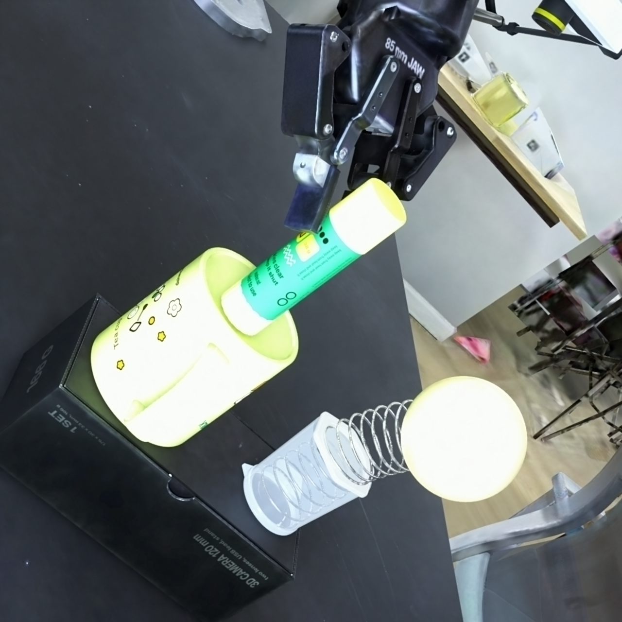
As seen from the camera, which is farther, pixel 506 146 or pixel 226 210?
pixel 506 146

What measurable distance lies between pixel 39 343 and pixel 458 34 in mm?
337

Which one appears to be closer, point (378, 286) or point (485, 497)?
point (485, 497)

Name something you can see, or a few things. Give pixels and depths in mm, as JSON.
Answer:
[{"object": "yellow ball", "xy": [465, 415], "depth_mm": 638}, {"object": "black box", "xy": [88, 470], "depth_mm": 681}, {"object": "yellow green mug", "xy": [169, 364], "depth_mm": 652}, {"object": "glue stick", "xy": [252, 296], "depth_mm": 632}]

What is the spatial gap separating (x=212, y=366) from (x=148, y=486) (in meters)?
0.10

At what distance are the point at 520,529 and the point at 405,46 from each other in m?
1.17

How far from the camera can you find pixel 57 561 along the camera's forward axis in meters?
0.68

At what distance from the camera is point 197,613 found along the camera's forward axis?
0.74m

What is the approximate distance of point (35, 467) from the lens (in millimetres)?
683

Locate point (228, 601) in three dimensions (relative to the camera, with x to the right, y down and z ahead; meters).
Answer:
(-0.053, 0.188, 0.736)

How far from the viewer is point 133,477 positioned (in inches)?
26.85

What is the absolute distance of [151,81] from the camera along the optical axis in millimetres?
1160

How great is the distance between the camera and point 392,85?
0.63m

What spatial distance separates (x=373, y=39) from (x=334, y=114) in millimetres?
45

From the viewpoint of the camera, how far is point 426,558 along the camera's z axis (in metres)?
1.04

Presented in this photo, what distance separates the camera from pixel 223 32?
55.24 inches

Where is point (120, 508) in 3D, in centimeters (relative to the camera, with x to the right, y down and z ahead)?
(-11.7, 12.1, 69.6)

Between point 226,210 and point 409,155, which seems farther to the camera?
point 226,210
